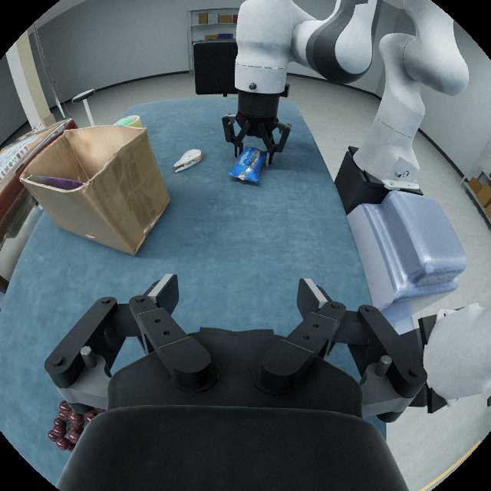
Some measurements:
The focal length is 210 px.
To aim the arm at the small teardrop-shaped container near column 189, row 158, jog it 114 mm left and 149 mm up.
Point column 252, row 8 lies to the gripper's right.
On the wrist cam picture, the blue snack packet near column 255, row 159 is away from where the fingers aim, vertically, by 136 mm up.
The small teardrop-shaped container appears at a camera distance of 432 mm.
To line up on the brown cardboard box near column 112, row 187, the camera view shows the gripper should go up.
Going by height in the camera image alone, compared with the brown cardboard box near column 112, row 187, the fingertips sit lower.
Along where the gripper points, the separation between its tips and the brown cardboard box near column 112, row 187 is 91 mm.
